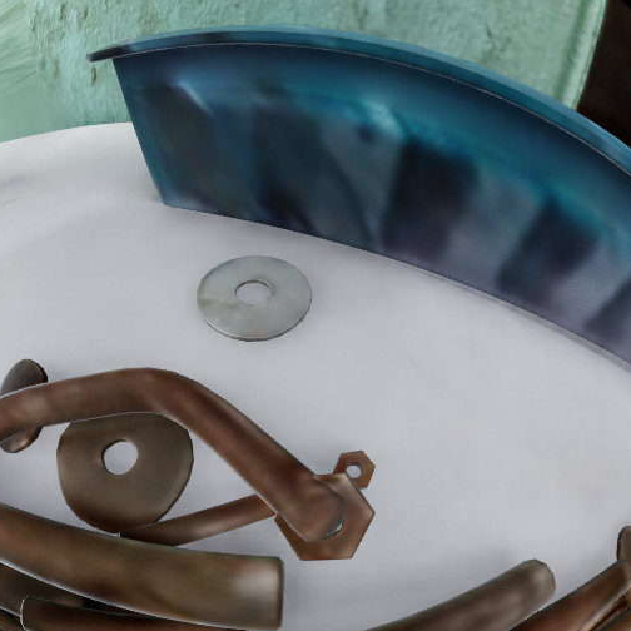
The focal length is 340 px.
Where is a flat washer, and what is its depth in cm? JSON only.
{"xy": [262, 321], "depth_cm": 7.4}
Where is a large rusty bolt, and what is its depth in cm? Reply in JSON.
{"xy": [98, 564], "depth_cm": 3.0}
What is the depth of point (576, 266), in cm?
6.2
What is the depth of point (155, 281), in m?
0.08
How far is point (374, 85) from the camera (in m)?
0.05
